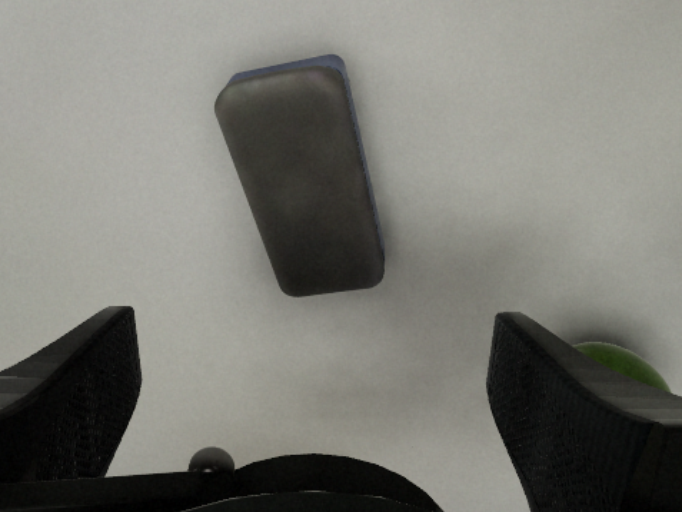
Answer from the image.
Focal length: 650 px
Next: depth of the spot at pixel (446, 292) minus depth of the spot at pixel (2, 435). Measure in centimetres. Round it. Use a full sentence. Compared with the spot at pixel (2, 435), the spot at pixel (446, 292) is farther from the lens by 26 centimetres.
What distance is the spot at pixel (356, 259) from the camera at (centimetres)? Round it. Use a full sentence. The distance between the camera and the spot at pixel (356, 259) comes out to 31 centimetres.
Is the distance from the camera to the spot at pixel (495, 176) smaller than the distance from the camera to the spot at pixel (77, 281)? Yes.
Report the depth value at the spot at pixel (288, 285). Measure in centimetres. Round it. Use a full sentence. The camera is separated from the spot at pixel (288, 285) by 32 centimetres.
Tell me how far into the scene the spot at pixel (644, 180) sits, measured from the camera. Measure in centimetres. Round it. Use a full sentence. Along the camera's viewing axis, the spot at pixel (644, 180) is 30 centimetres out.
